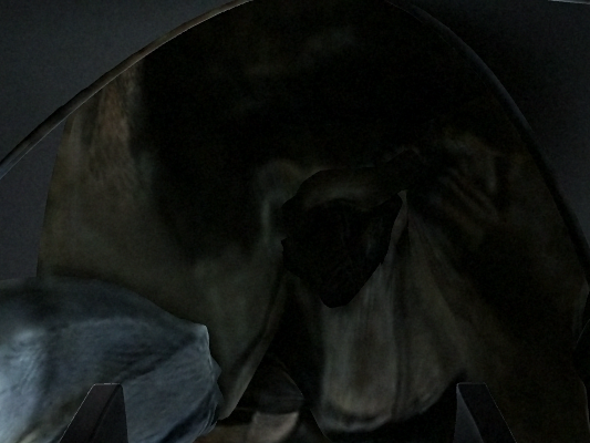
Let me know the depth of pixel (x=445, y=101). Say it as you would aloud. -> thirty-seven centimetres
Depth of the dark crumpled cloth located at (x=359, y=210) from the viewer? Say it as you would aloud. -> thirty-four centimetres
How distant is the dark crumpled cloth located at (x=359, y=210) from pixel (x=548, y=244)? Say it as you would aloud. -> fourteen centimetres
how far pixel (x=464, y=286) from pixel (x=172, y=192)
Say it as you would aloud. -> twenty-one centimetres
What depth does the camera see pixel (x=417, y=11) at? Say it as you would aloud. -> fifteen centimetres
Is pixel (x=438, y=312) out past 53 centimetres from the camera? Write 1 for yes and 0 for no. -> 0
